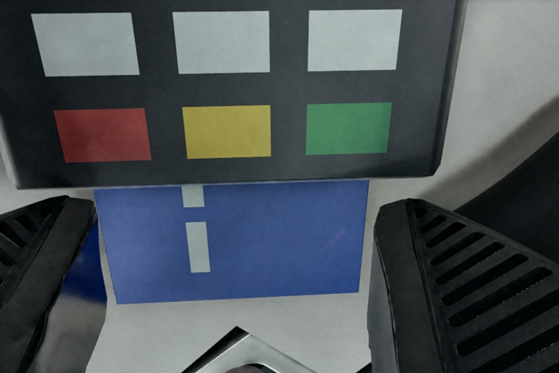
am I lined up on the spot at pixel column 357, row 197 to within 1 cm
No
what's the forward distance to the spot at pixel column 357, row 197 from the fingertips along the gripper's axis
1.8 cm forward.
